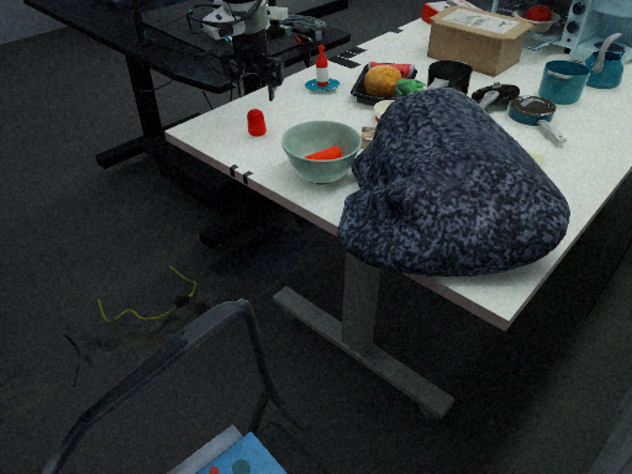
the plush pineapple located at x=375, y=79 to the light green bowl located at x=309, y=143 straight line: 0.36 m
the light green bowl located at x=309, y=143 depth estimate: 1.15 m
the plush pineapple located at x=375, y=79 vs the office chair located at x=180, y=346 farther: the plush pineapple
